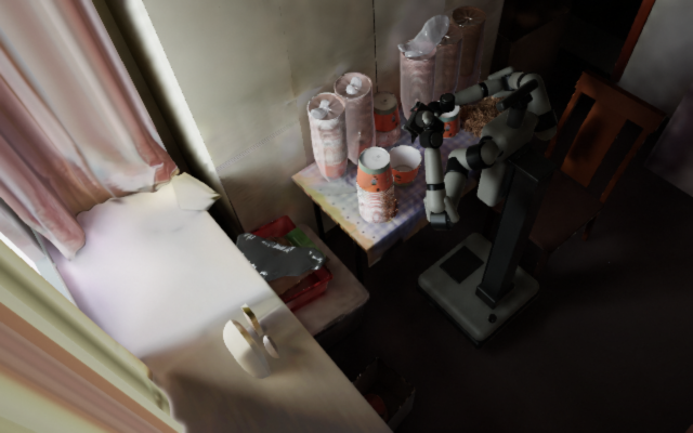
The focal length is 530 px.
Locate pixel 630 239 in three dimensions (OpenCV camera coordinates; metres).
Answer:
(1.685, 0.138, 3.153)

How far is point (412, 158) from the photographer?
2.595 meters

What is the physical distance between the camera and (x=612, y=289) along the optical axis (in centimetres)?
297.9

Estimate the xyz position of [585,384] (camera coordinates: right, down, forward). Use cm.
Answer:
(120.9, 85.3, 269.3)

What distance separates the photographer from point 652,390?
2.655 m

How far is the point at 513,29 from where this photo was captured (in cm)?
380.6

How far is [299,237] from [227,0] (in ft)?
3.975

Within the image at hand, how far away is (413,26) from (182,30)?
3.921ft

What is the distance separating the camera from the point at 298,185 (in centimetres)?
266.4

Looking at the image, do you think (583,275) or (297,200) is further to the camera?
(583,275)

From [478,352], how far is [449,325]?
20.5cm

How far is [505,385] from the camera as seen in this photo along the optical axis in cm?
271.7

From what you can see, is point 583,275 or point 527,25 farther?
point 527,25

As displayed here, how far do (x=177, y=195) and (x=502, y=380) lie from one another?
184.9cm

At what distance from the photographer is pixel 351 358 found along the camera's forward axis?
2.855m

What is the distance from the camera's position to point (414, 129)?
191.6cm

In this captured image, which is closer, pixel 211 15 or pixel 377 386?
pixel 211 15

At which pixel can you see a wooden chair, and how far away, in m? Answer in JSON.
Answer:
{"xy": [607, 109], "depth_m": 2.549}
